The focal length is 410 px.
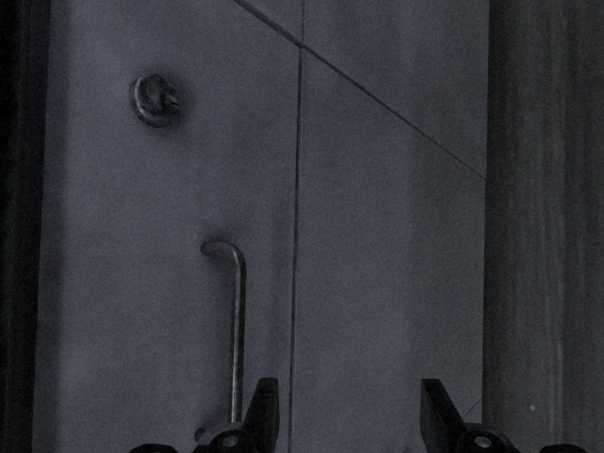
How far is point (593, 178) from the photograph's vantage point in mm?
723

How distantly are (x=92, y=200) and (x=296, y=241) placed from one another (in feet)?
0.468

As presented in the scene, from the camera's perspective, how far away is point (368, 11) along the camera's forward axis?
383mm

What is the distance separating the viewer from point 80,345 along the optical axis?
17.7 centimetres

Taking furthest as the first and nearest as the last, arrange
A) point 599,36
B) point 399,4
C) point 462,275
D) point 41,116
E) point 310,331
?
point 599,36 → point 462,275 → point 399,4 → point 310,331 → point 41,116

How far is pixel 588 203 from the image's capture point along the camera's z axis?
724mm

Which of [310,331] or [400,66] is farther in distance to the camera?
[400,66]

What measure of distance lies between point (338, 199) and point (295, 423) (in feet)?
0.572

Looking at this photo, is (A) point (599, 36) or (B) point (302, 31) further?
(A) point (599, 36)

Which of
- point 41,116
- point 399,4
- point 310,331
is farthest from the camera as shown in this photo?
point 399,4

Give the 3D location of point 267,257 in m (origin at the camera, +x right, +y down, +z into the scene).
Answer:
(-0.022, 0.021, 0.269)

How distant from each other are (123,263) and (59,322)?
0.115 ft

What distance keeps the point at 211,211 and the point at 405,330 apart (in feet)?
0.959

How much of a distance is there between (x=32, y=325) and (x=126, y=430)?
0.212 feet

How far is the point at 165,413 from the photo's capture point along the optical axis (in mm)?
206

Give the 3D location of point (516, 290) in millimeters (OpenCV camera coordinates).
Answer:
(433, 130, 785)

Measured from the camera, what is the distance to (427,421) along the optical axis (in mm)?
132

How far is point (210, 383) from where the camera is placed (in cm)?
22.9

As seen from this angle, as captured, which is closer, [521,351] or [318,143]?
[318,143]

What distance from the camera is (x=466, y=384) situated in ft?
2.067

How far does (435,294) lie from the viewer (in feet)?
1.703

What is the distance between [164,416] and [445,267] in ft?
1.448

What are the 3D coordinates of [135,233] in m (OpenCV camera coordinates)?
(-0.078, 0.004, 0.198)
